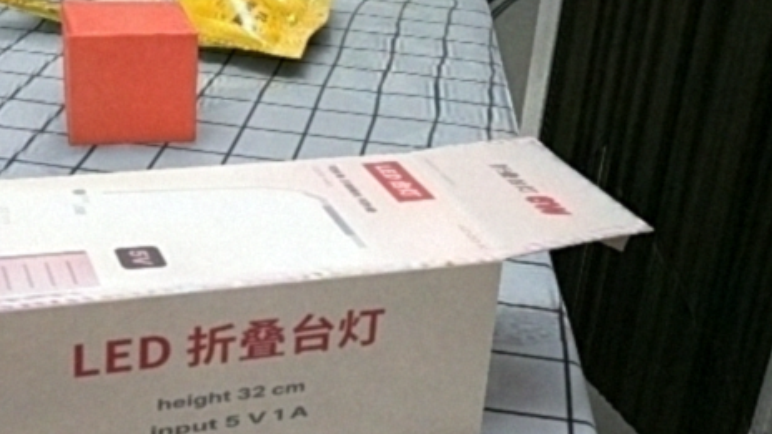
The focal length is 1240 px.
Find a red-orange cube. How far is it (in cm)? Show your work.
Pixel: (122, 52)
Edge pixels: (63, 73), (197, 73)
Size in the image = 197 - 63 = 134 px
Physical size: about 7.6 cm
Distance from the camera = focal length * physical size / size in the image = 1240 * 7.6 / 134 = 70.3 cm
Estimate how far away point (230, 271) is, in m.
0.414
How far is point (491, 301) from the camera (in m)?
0.445
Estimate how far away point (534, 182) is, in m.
0.498
